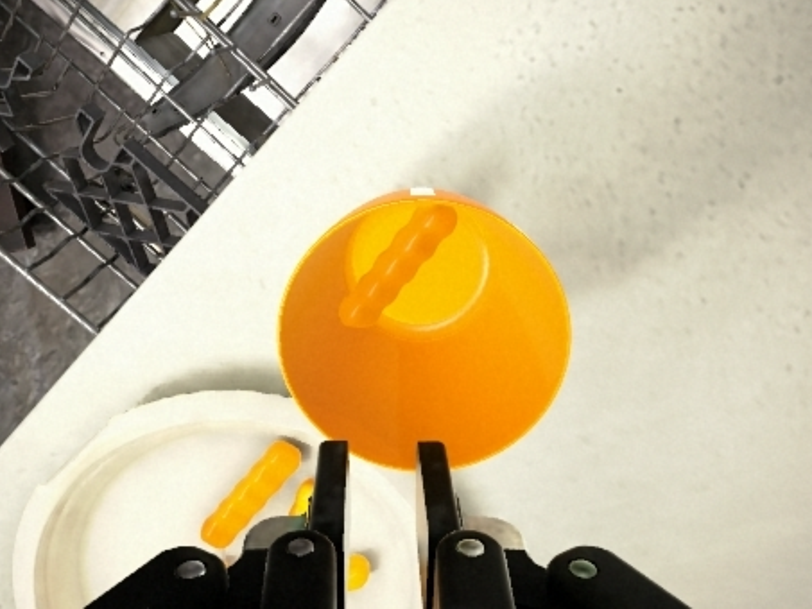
1. How much do the fingers need to go left or right to get in line with the toy fry at x=271, y=477?
For the toy fry at x=271, y=477: 4.0cm to the left.
2. How much do the fingers need to go left or right to get in line with the surface at x=488, y=178?
For the surface at x=488, y=178: 3.8cm to the right.
3. How much do the fingers need to go left or right to get in line with the surface at x=642, y=174?
For the surface at x=642, y=174: 9.0cm to the right.
4. How much do the fingers need to go left or right to get in line with the surface at x=119, y=364?
For the surface at x=119, y=364: 9.7cm to the left.
